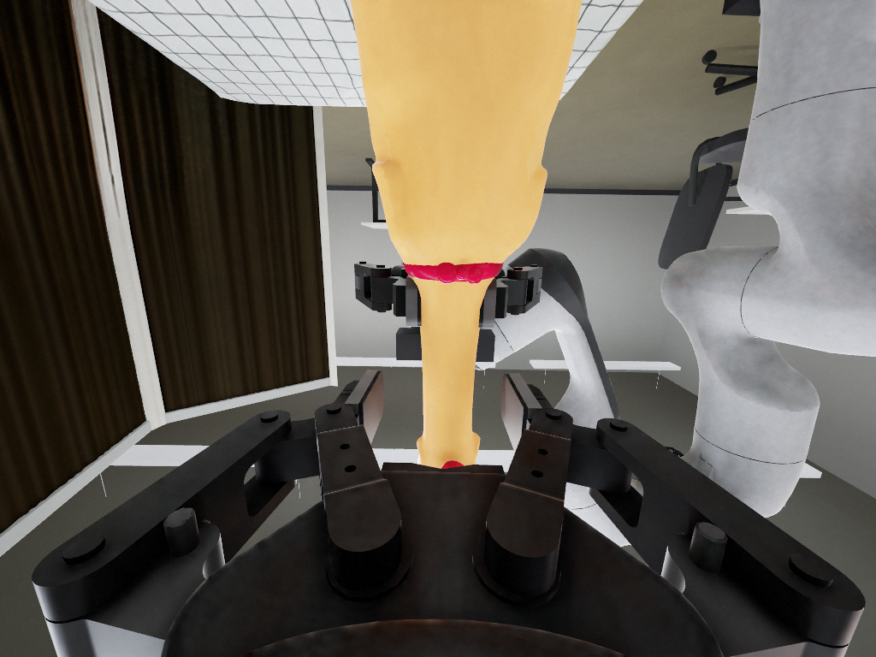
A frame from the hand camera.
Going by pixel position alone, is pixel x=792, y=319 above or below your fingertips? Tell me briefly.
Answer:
Pixel x=792, y=319 appears above the fingertips in the photo.
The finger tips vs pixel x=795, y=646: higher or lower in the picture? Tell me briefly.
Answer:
The finger tips are higher in the picture.
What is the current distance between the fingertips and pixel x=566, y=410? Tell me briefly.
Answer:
About 34.4 cm from pixel x=566, y=410.
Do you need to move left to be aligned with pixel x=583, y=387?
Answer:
no
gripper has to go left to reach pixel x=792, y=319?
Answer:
no
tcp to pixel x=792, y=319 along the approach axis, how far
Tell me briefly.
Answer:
About 19.9 cm, forward only.
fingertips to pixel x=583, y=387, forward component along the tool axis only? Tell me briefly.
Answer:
About 24.9 cm.
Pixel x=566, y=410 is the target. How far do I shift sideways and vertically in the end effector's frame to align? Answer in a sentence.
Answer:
The sideways and vertical offset from the gripper's axis to pixel x=566, y=410 is 16.6 cm to the right and 14.3 cm down.
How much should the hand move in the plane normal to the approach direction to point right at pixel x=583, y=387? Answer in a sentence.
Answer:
Move 17.8 cm to the right and 10.3 cm down.
